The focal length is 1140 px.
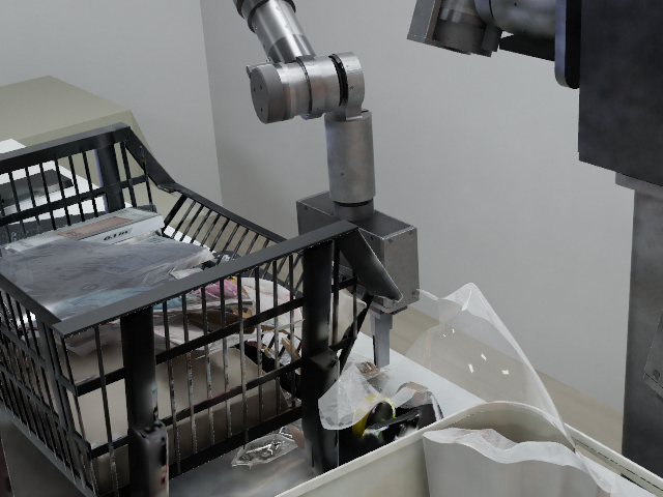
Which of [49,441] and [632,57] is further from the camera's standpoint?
[632,57]

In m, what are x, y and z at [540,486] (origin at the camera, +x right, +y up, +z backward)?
(0.167, -0.190, -0.913)

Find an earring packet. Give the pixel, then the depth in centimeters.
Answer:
[259, 446], 111.2 centimeters

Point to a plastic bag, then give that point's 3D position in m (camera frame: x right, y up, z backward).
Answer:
[478,465], at (0.119, -0.176, -0.921)

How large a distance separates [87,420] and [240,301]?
181 millimetres

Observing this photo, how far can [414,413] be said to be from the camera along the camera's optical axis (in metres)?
1.116

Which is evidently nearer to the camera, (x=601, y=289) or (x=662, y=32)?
(x=662, y=32)

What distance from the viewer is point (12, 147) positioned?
2085mm

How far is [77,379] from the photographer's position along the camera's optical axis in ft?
3.531

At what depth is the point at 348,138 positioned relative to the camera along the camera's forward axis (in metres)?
1.132

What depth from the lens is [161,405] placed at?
1041 millimetres

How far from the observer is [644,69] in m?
1.190

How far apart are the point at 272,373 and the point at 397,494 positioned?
0.531 ft

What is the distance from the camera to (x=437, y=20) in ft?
4.758

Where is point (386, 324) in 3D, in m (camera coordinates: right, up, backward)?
(0.059, -0.081, -1.211)

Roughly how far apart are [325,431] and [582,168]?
83.22 inches

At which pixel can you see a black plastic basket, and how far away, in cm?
[314,344], 104.8 cm

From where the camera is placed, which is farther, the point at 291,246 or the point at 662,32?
the point at 662,32

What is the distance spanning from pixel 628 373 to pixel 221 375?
53.4 centimetres

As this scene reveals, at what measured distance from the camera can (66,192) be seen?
1858mm
